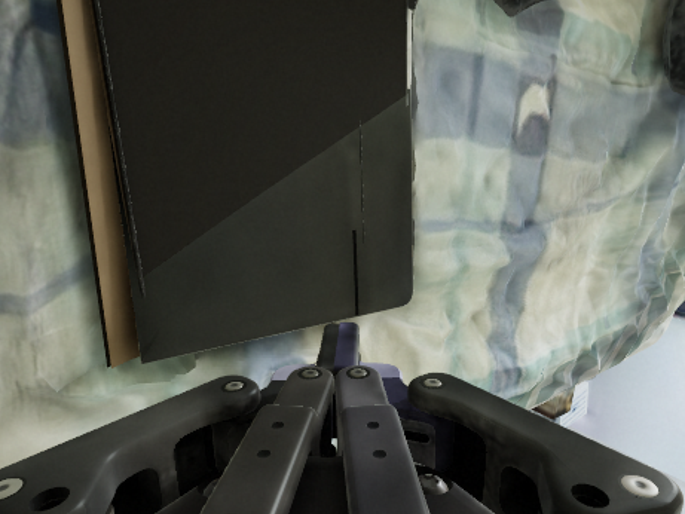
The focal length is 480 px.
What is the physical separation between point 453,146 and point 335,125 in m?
0.129

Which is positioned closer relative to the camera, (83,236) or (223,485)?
(223,485)

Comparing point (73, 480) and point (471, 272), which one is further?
point (471, 272)

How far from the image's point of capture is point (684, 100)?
2.061 ft

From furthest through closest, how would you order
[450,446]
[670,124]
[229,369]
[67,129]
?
[670,124] → [229,369] → [67,129] → [450,446]

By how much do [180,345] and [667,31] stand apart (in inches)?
25.01

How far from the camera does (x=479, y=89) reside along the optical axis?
44.2 centimetres

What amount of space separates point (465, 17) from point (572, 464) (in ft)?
1.341

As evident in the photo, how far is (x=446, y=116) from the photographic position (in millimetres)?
421

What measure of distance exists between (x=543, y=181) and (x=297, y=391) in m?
0.479

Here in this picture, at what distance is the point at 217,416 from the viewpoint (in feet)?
0.361

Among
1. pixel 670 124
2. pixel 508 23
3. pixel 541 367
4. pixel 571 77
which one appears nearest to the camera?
pixel 508 23

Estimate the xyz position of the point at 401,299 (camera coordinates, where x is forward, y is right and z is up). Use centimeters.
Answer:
(41.1, 5.1, -3.7)

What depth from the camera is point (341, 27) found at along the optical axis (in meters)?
0.345

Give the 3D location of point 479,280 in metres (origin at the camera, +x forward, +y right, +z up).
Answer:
(0.486, 0.139, -0.024)

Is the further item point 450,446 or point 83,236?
point 83,236

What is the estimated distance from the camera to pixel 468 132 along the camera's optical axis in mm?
443

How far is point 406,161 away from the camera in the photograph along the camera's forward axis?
39.6cm

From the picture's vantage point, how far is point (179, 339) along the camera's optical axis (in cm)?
31.5

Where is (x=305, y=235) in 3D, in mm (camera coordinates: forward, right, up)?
(355, -27, 15)

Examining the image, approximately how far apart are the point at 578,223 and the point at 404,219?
0.261m

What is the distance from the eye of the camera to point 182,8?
11.26 inches

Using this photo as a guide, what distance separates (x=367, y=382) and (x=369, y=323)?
307 mm
